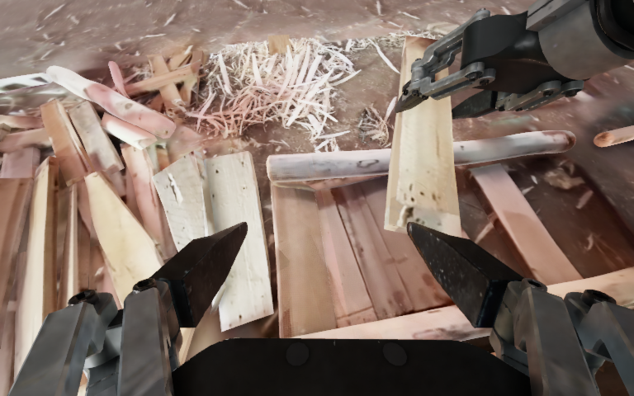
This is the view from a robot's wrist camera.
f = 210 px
Please identify which of point (580,24) and the pale board at (253,304) is nearest the camera.
Answer:
Point (580,24)
Please identify which of point (296,332) and point (522,85) is nearest the camera.
Answer:
Point (522,85)
Please identify which of point (469,283) and point (243,316) is nearest the camera.
Answer:
Point (469,283)
How far would I have to move to get from the pale board at (253,304) to point (580,24) in a straight line? (in mm)
Answer:
360 mm
Along the viewing direction, how far away is point (56,69)? (in mm)
Answer:
492 mm
What's the distance from my viewpoint to point (264,73)? (in mm)
Answer:
516 mm
